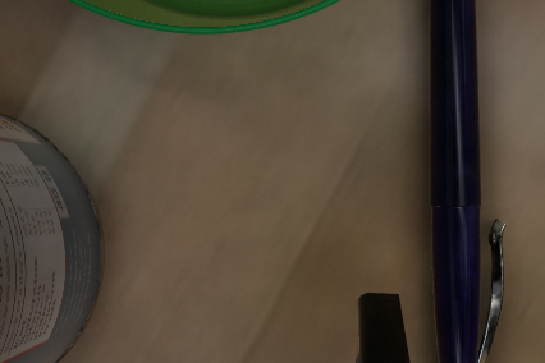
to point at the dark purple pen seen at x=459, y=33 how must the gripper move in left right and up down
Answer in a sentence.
Shift 0.0 centimetres to the left and 4.2 centimetres up.

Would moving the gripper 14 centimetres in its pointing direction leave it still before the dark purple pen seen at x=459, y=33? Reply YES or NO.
NO

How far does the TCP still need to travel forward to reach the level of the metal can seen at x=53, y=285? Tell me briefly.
About 3.3 centimetres, forward only.

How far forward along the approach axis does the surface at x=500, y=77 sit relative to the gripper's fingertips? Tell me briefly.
Around 8.8 centimetres forward.

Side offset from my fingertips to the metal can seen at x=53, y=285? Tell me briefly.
8.9 centimetres to the left, approximately.

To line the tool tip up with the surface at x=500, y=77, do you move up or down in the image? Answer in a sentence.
Go up.

